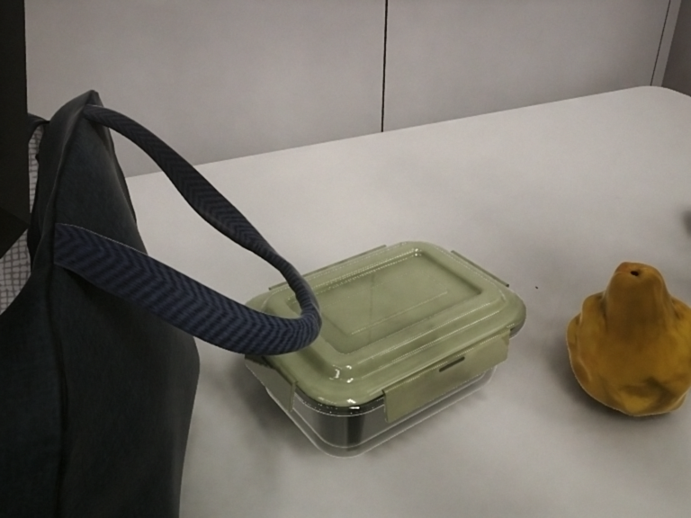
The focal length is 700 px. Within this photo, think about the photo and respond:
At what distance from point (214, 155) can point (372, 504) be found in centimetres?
42.0

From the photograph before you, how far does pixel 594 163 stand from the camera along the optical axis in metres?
0.673

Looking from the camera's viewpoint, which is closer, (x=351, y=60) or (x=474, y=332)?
(x=474, y=332)

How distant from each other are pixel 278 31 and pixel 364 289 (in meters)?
0.348

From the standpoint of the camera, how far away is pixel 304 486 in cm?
34.1

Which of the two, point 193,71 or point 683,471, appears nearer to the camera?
point 683,471

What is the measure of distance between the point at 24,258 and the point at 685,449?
0.372m

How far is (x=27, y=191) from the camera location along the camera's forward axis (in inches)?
4.69

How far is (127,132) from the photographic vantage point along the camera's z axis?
28.1 centimetres

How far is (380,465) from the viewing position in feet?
1.157

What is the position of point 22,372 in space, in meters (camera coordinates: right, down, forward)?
(-0.076, 0.027, 0.164)

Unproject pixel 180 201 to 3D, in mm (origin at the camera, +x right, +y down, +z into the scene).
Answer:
(-140, -48, 591)

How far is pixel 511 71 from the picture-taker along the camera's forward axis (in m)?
0.781

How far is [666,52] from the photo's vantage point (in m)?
0.879

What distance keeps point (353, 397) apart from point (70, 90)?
40.6cm

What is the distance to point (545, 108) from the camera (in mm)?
801

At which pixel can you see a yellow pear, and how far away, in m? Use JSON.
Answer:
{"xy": [611, 330], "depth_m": 0.362}

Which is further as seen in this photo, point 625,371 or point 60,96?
point 60,96
